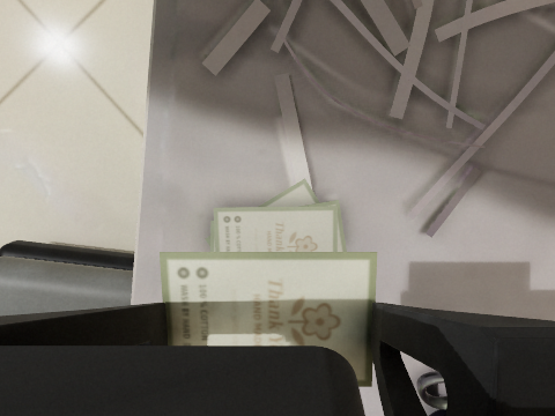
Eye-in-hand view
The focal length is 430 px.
Q1. Tell me how far into the scene the spot at pixel (x=545, y=258) sits, measured from the camera. [mm] Reply in plain English.
A1. 236mm from the camera.

Q2. What's the 3D distance the card located at (x=342, y=243) to the spot at pixel (x=312, y=20)? [mm] Reply in plain English.
A2. roughly 116mm

Q3. Judging from the image, how far is the spot at pixel (x=1, y=199) from the long white paper strip located at (x=298, y=155)? [mm] Reply in plain English.
A3. approx 944mm

Q4. how far away is the long white paper strip located at (x=298, y=155) from the camera in this shot
[mm] Reply in plain English.
A4. About 228mm.

